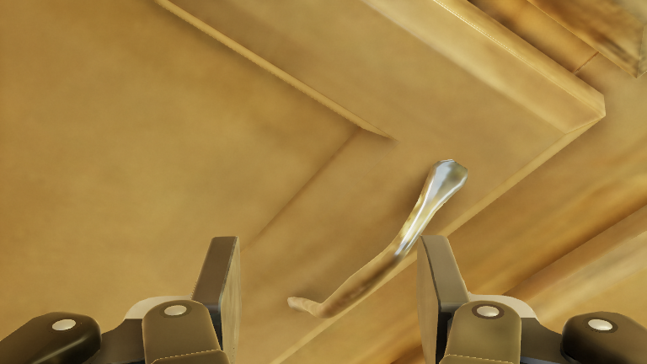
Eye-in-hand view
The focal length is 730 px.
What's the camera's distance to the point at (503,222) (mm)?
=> around 301 mm
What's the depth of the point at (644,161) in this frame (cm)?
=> around 26.6 cm
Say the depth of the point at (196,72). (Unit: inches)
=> around 10.3 in
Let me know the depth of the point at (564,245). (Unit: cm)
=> around 30.5 cm
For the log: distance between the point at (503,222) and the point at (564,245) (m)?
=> around 0.028 m
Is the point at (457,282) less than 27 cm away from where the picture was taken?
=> yes
